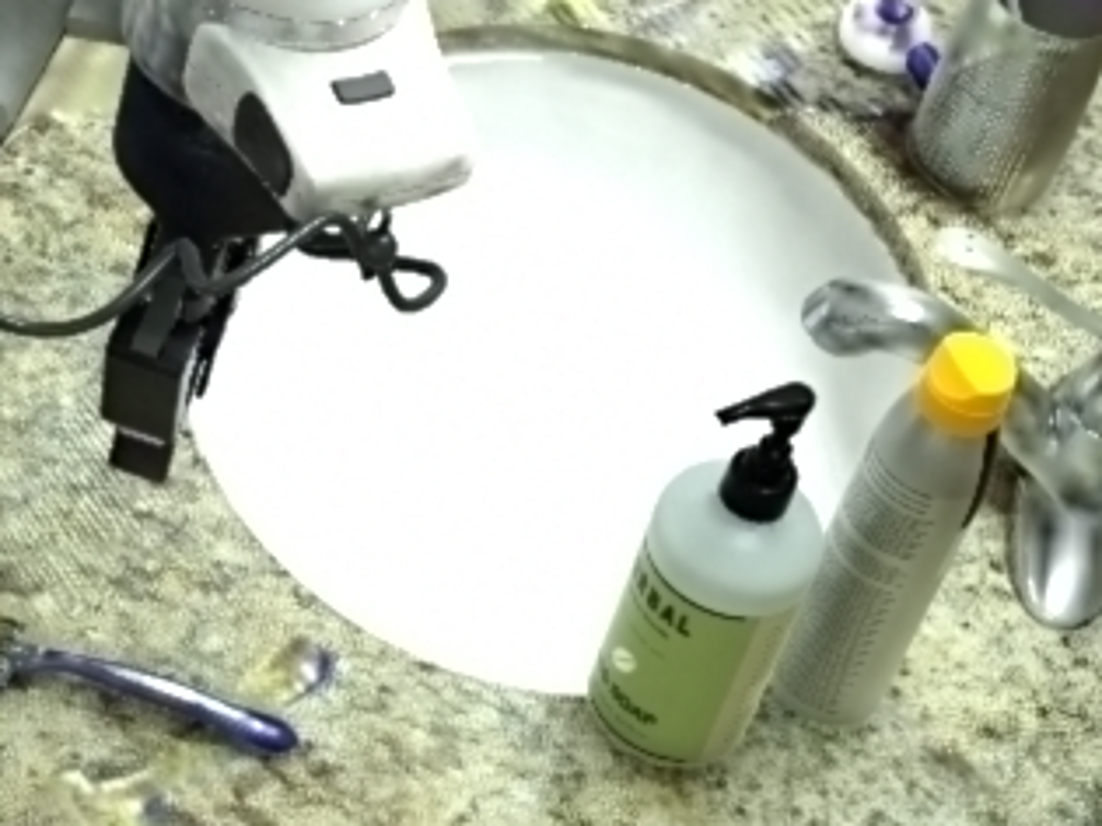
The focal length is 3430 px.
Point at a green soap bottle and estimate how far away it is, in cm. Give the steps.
Position in the image: (701, 652)
Opposite edges: (626, 581), (782, 650)
Size in the image = sqrt((782 - 626)**2 + (650 - 581)**2) = 171 px
Actual size ~ 6.7 cm
Distance = focal length * actual size / size in the image = 3430 * 6.7 / 171 = 134.4 cm
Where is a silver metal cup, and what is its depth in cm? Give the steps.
Position in the image: (1026, 113)
Opposite edges: (944, 46), (1087, 110)
Size in the image = sqrt((1087 - 944)**2 + (110 - 46)**2) = 157 px
Actual size ~ 7.4 cm
Distance = focal length * actual size / size in the image = 3430 * 7.4 / 157 = 161.7 cm
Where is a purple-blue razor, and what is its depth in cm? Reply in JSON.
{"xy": [190, 705], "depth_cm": 132.1}
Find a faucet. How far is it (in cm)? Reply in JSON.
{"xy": [1082, 488], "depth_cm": 150.1}
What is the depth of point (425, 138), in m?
1.061
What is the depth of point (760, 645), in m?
1.326
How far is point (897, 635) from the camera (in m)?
1.374
